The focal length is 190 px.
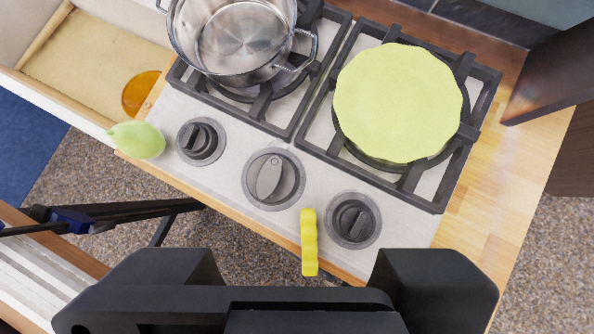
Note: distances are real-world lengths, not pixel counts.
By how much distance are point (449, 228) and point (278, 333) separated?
203 millimetres

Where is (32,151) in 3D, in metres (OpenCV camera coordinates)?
(-0.952, -0.055, 0.699)

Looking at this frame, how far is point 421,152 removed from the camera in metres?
0.144

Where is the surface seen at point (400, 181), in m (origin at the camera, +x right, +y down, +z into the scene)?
(0.084, 0.012, 0.158)

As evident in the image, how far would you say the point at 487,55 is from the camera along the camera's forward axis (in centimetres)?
19.1

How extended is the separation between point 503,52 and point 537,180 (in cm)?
12.7

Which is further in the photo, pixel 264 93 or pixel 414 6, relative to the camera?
pixel 414 6

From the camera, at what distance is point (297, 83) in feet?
0.564

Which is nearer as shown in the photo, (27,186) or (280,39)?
(280,39)

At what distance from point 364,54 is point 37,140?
1.125 m

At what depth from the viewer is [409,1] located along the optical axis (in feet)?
0.647

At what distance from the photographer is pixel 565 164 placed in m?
0.501

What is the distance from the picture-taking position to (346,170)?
0.553ft

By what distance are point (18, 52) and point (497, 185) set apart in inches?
26.85

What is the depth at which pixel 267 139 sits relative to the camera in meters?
0.182

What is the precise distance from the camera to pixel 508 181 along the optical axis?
17.6 cm

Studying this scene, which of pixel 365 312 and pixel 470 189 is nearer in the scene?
pixel 365 312
